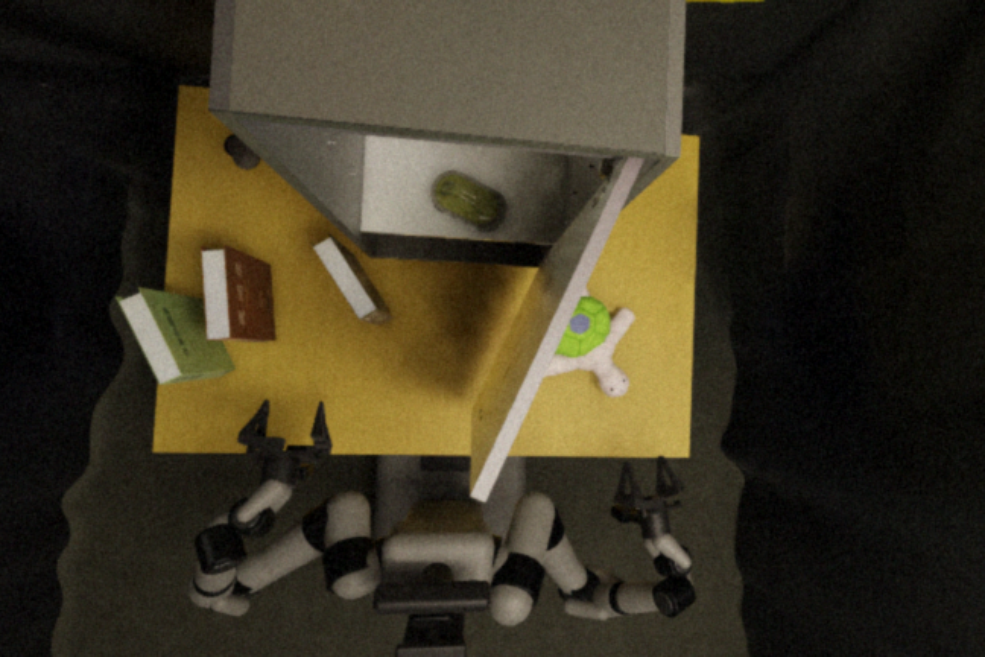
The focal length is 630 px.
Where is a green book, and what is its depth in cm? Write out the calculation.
Location: (177, 361)
Edge pixels: (155, 290), (199, 380)
Apparent size = sqrt((199 - 155)^2 + (380 - 290)^2) = 100 px
Physical size ≈ 19.3 cm
Distance = focal length * physical size / apparent size = 630 * 19.3 / 100 = 121.6 cm
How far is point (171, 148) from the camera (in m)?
1.755
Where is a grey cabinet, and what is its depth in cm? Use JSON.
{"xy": [341, 111], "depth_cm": 53.2}
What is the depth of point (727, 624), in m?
2.346
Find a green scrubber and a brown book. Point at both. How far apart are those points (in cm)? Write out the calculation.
Green scrubber: at (479, 206), depth ≈ 111.1 cm
Brown book: at (242, 312), depth ≈ 121.2 cm
Gap in the image plane ≈ 50.5 cm
Depth gap = 121.2 - 111.1 = 10.1 cm
Straight-line distance = sqrt(gap in the image plane^2 + depth gap^2) = sqrt(50.5^2 + 10.1^2) = 51.5 cm
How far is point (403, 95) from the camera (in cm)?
54.1
